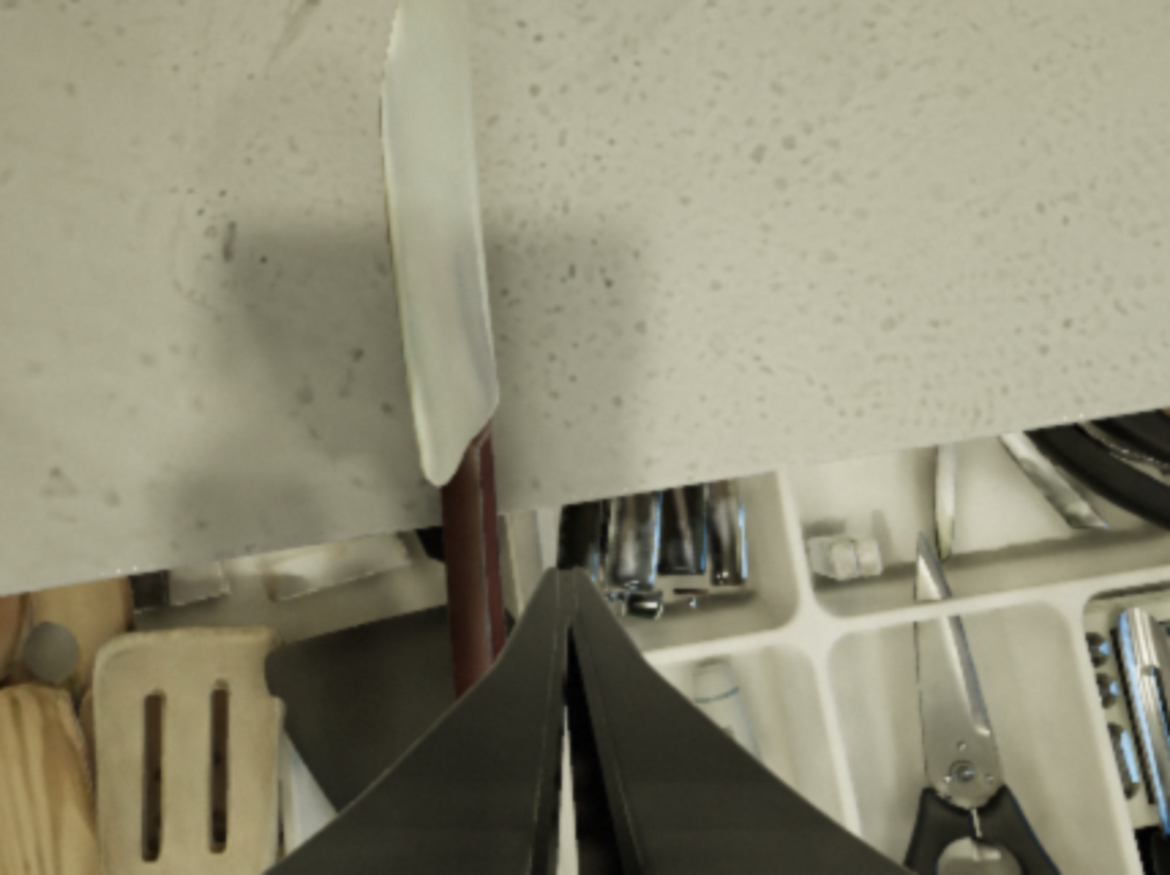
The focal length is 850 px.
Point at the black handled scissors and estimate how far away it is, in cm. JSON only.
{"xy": [961, 761], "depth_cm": 30.0}
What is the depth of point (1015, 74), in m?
0.21
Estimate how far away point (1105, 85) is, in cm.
21.5
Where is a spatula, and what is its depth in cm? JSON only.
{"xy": [437, 14], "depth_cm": 15.2}
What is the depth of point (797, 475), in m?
0.35
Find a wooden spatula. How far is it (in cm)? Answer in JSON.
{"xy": [53, 827], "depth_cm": 27.5}
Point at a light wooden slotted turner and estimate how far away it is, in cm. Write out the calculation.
Pixel: (189, 685)
Endpoints: (96, 749), (280, 749)
Size in the image = 280 - 96 = 184 px
True size ≈ 5.8 cm
Depth = focal length · true size / size in the image = 850 · 5.8 / 184 = 26.8 cm
